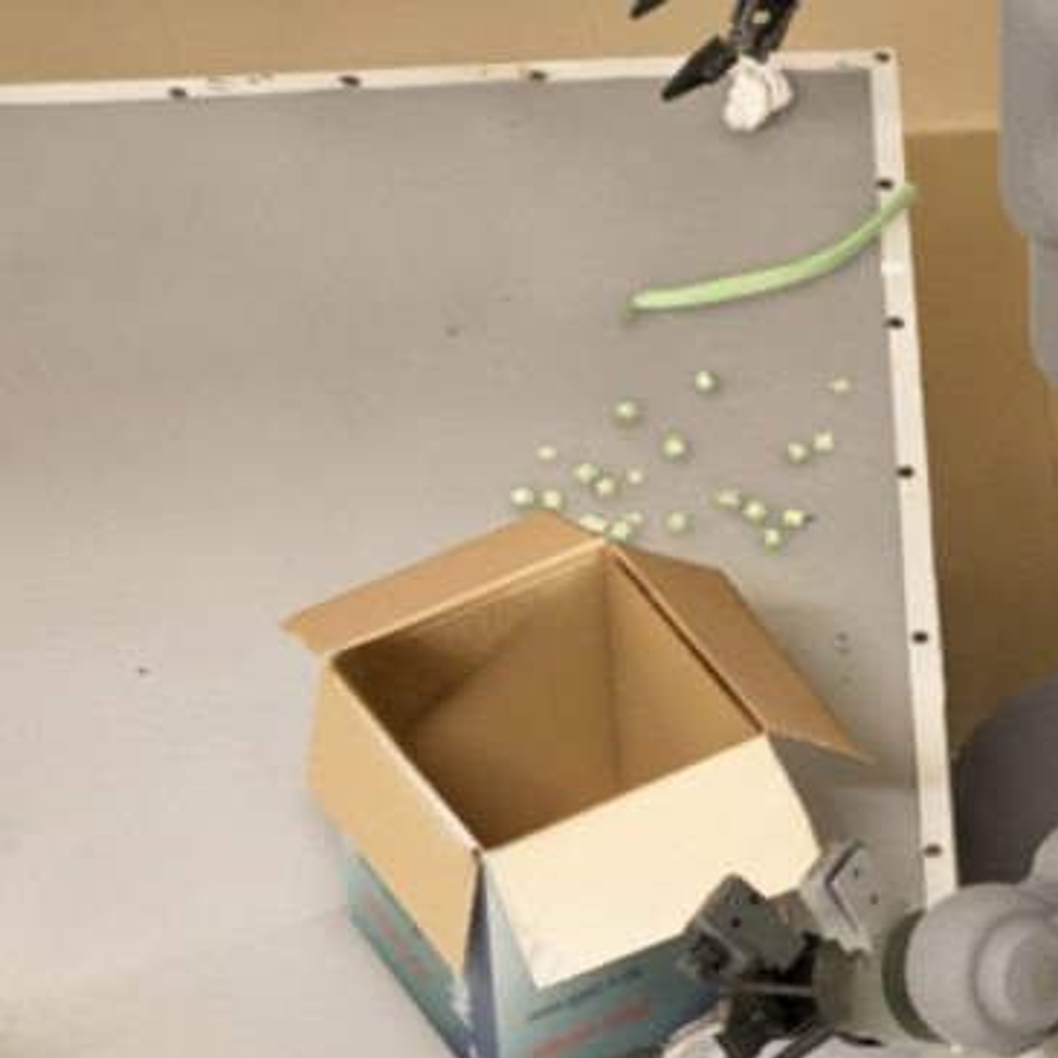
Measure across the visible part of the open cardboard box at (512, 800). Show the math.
Actual size ≈ 32.6 cm
Edge pixels: (353, 922), (756, 617)
Apparent size = √((756 − 353)² + (922 − 617)²) = 505 px
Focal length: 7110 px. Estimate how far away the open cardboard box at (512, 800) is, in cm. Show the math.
Distance from the camera = focal length × actual size ÷ apparent size = 7110 × 32.6 ÷ 505 = 459.0 cm
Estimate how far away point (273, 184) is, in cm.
504.8
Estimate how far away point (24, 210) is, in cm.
503.2
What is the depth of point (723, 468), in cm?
484.6
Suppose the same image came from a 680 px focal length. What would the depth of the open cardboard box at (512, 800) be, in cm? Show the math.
Distance from the camera = focal length × actual size ÷ apparent size = 680 × 32.6 ÷ 505 = 43.9 cm
